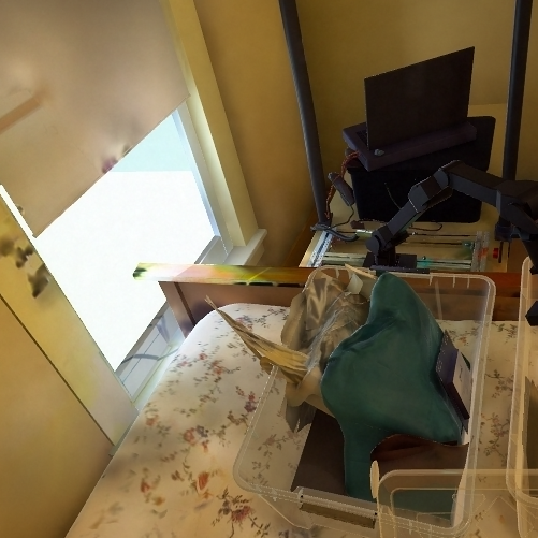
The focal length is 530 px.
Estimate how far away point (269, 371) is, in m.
1.068
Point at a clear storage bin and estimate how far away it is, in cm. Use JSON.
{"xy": [270, 455], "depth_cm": 102.1}
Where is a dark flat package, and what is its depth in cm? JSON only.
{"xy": [453, 386], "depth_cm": 97.6}
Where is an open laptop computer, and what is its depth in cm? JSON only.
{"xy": [419, 107], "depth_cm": 158.3}
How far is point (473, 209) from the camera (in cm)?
161.7
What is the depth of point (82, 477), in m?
1.530
